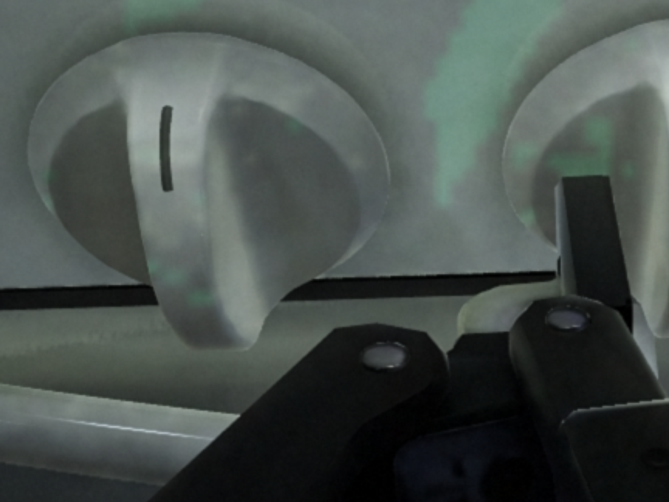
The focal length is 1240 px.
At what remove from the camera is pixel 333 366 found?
120mm

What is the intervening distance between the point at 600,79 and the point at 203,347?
2.92 inches

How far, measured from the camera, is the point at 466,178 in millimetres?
204

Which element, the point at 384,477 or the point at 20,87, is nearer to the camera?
the point at 384,477

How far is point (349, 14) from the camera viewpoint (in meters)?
0.179

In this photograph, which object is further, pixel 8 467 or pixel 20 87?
pixel 8 467

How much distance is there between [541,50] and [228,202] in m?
0.051

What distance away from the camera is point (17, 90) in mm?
196

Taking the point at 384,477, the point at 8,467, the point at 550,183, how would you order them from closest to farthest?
the point at 384,477, the point at 550,183, the point at 8,467

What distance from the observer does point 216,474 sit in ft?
0.349

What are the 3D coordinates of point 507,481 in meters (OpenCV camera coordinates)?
(0.017, 0.023, 0.123)

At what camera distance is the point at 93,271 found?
0.750 ft

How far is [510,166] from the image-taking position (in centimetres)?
18.9

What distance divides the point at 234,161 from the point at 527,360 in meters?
0.076

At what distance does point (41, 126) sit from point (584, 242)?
8.7 centimetres

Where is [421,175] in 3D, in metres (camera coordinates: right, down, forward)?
(0.014, -0.012, 0.204)

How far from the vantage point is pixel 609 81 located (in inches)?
6.72

